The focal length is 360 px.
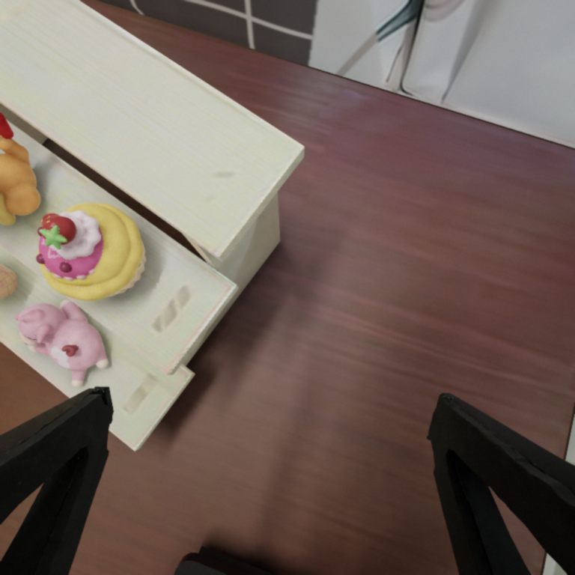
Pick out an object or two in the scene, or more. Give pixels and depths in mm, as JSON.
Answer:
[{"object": "yellow toy", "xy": [93, 239], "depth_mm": 173}]

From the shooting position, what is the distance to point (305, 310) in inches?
12.81

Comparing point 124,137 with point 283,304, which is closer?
point 124,137

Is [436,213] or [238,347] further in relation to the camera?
[436,213]

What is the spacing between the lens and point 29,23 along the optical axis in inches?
7.20

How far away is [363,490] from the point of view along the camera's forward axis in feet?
0.976

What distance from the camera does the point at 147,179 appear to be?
0.548 feet

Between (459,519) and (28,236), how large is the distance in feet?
0.847

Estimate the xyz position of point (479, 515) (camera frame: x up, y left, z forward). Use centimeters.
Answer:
(-5.0, -4.2, 8.0)

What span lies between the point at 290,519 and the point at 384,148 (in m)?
0.341

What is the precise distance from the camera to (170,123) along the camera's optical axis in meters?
0.172

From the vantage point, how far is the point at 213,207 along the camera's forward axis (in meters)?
0.164

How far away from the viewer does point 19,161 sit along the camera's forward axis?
0.698ft

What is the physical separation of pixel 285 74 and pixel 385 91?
4.06 inches

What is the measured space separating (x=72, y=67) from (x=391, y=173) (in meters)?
0.267

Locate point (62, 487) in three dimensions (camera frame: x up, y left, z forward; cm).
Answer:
(-4.4, 5.0, 8.1)

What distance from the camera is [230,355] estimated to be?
1.044 ft

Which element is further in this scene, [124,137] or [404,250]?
[404,250]
